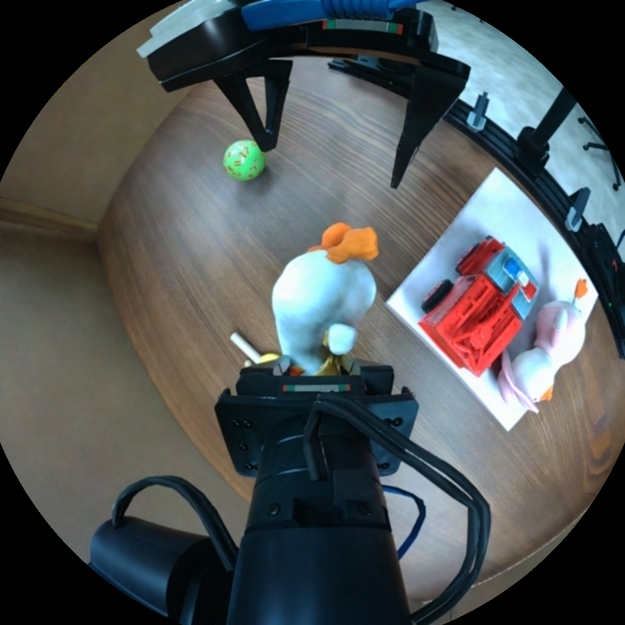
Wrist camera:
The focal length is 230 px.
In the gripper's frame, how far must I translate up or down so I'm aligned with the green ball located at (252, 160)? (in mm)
up 228 mm
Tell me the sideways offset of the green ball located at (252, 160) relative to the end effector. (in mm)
left 88 mm
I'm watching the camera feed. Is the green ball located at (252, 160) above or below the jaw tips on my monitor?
above
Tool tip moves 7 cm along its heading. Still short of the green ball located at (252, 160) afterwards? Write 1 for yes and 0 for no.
1
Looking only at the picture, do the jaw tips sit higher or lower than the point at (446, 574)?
higher
